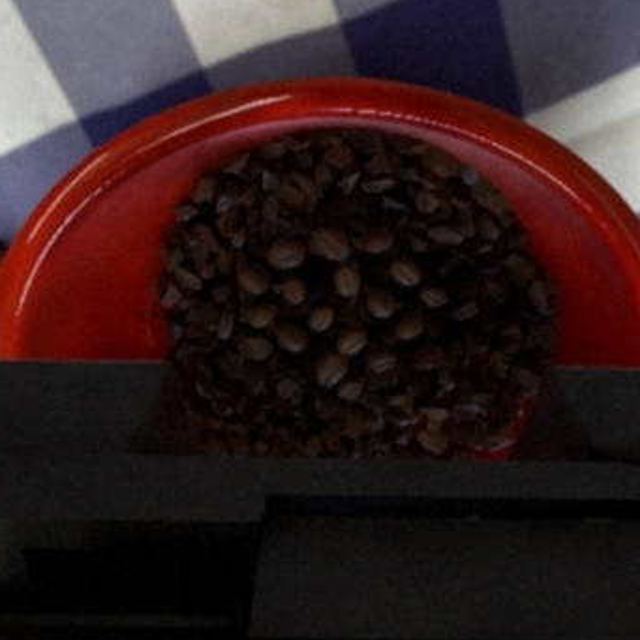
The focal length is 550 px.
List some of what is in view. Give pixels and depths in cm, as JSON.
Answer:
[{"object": "red bowl", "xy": [580, 239], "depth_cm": 12.3}]

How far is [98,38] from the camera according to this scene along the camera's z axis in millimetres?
138

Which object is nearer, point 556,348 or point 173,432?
point 173,432

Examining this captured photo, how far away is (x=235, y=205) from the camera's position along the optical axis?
0.151 metres

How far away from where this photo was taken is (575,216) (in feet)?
0.370

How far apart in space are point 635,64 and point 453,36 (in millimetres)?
53

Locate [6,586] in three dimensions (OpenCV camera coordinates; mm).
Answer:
(-22, 18, 43)

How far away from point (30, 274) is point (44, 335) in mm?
24

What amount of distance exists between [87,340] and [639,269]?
0.137 metres

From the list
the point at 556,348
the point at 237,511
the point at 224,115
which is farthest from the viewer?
the point at 556,348

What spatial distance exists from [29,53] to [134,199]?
5.7 centimetres

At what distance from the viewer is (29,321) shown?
0.414 ft

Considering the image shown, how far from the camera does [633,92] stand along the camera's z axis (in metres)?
0.144

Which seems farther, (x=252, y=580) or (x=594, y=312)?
(x=594, y=312)

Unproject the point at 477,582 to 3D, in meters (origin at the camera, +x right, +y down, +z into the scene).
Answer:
(0.010, 0.015, 0.037)

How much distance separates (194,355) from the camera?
18.0 centimetres

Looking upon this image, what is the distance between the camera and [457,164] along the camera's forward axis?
0.135 metres

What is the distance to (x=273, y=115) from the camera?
0.096 metres
